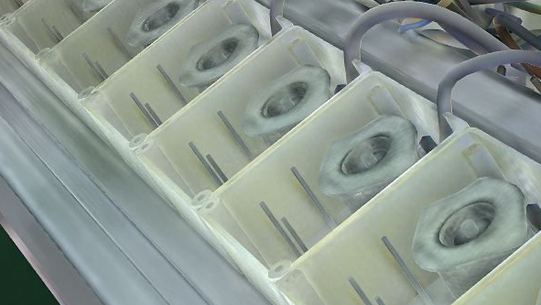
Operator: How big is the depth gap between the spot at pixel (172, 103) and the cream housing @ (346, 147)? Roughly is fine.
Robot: about 10 cm
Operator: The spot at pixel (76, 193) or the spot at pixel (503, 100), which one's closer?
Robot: the spot at pixel (503, 100)
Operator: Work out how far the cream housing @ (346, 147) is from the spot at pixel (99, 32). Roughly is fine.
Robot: about 16 cm
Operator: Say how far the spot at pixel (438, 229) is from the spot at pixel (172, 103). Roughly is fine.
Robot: about 16 cm
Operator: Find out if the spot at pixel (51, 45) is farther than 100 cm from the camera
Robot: no
